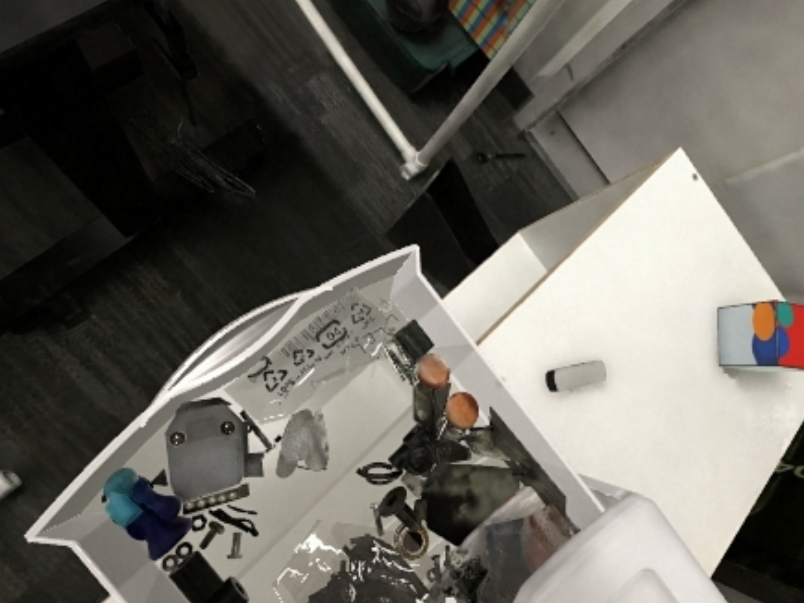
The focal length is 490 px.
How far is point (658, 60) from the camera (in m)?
1.12
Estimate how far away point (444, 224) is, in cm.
99.4
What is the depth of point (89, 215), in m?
1.02
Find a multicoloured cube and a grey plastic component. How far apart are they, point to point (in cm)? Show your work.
Multicoloured cube: at (797, 344), depth ~ 42.3 cm
Grey plastic component: at (211, 441), depth ~ 19.5 cm
Offset across the image ~ 40.2 cm
Depth offset = 42.3 - 19.5 = 22.8 cm
Straight-line distance = sqrt(offset across the image**2 + depth offset**2) = sqrt(40.2**2 + 22.8**2) = 46.2 cm
